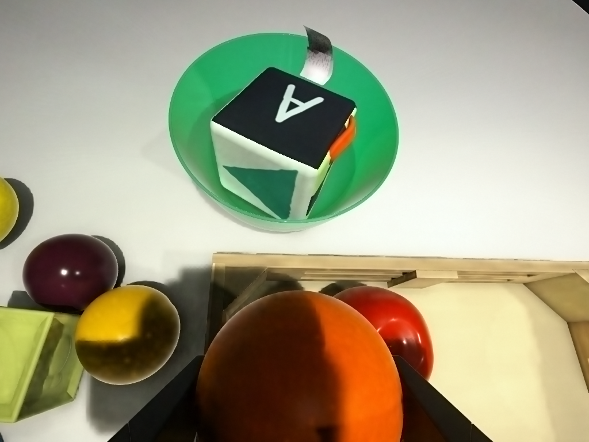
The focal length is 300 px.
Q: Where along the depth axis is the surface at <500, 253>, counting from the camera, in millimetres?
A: Approx. 280 millimetres.
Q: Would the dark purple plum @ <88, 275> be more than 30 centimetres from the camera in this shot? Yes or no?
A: No.
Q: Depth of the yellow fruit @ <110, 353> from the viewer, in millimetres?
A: Approx. 166 millimetres.
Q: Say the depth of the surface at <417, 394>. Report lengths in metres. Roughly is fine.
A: Approx. 0.09 metres.
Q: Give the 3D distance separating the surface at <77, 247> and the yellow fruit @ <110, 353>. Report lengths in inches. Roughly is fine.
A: Approx. 3 inches.
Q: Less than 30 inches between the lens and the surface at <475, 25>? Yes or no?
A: Yes.
